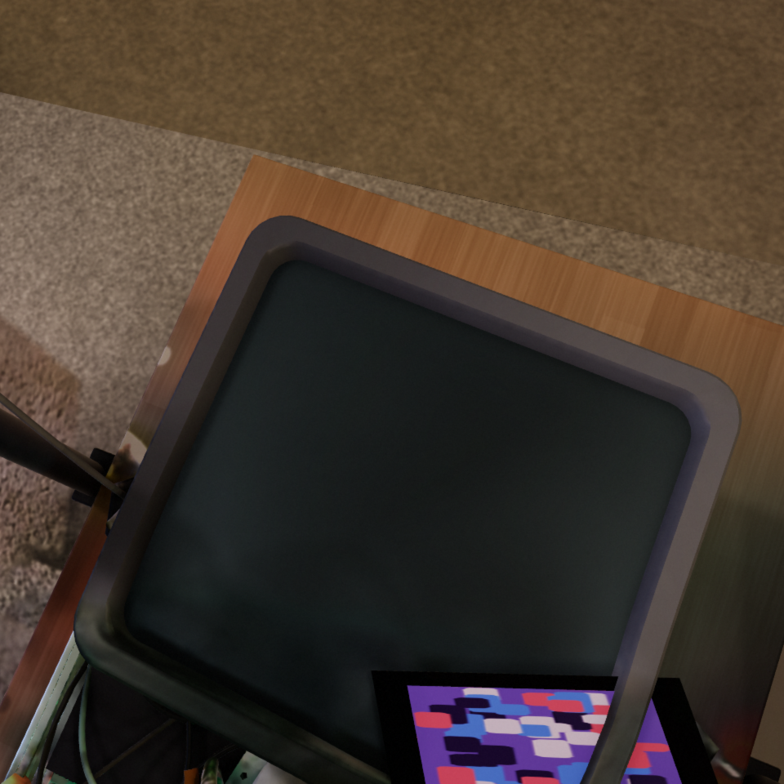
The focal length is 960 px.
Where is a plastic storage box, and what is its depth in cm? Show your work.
Position in the image: (362, 514)
Endpoints: (150, 442), (669, 638)
Size in pixels = √((669 − 150)² + (638 − 442)²) = 555 px
Real size ≈ 34.6 cm
Depth = focal length × real size / size in pixels = 960 × 34.6 / 555 = 59.8 cm
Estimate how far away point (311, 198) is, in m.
0.957
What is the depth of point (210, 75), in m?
1.821
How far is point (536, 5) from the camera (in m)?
1.789
